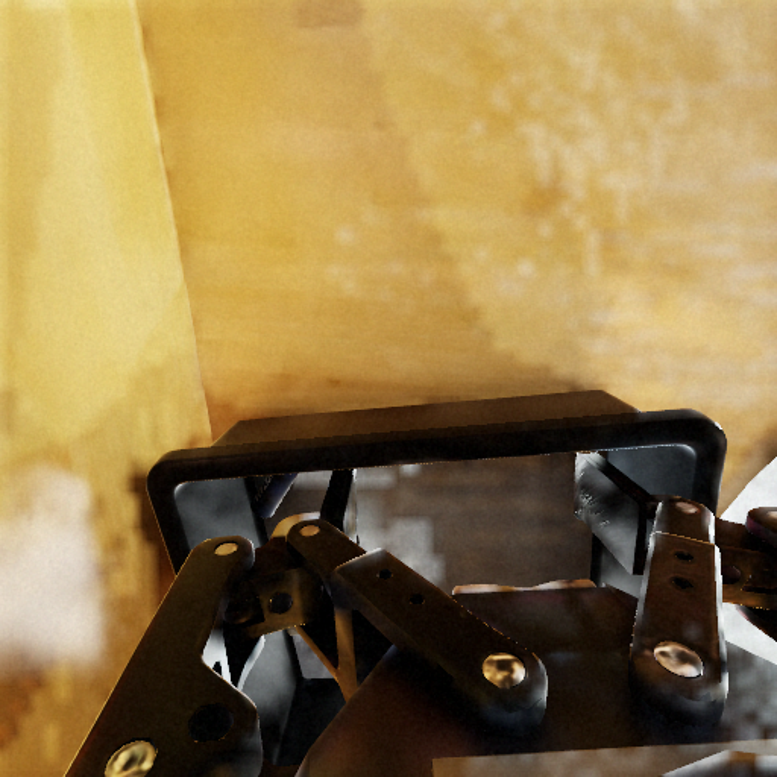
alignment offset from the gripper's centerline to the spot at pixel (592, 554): right by 6.5 cm / down by 4.8 cm
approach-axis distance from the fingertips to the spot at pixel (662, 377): 1.4 cm
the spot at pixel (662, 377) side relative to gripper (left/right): right
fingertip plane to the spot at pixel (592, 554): 2.0 cm
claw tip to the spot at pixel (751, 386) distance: 11.8 cm
